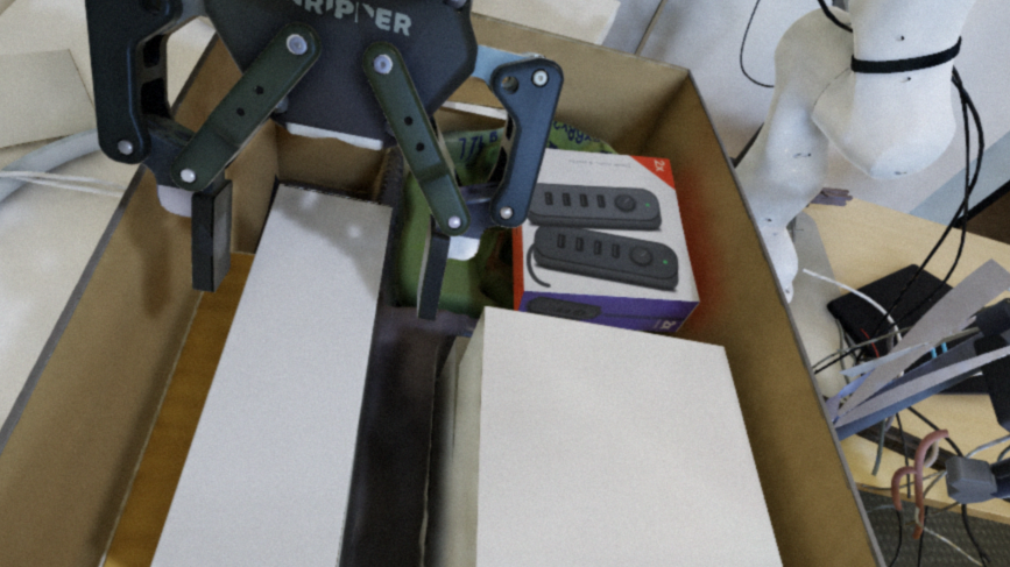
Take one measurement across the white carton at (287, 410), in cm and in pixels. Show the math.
Real size ≈ 5.4 cm
Edge pixels: (207, 394), (357, 424)
Size in the image = √((357 − 207)² + (424 − 394)²) = 153 px
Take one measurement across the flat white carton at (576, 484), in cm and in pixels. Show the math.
Real size ≈ 14.7 cm
Edge pixels: (452, 479), (762, 493)
Size in the image = √((762 − 452)² + (493 − 479)²) = 310 px
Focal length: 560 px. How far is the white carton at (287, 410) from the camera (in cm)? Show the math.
Distance from the camera = focal length × real size / size in the image = 560 × 5.4 / 153 = 19.8 cm
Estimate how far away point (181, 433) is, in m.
0.27
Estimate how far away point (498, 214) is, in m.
0.20
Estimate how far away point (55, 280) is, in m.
0.47
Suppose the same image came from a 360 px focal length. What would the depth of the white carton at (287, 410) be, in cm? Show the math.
Distance from the camera = focal length × real size / size in the image = 360 × 5.4 / 153 = 12.7 cm
